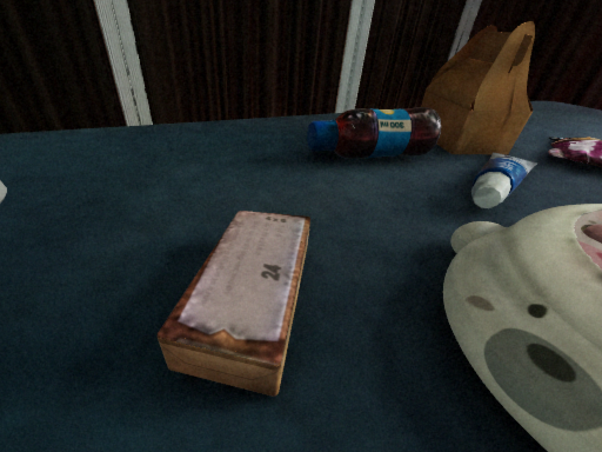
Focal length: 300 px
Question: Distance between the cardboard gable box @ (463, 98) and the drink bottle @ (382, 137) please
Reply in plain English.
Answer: A straight line from the cardboard gable box @ (463, 98) to the drink bottle @ (382, 137) would be 13.7cm long.

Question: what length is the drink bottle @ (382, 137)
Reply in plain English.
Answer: At its longest, the drink bottle @ (382, 137) measures roughly 12.6cm.

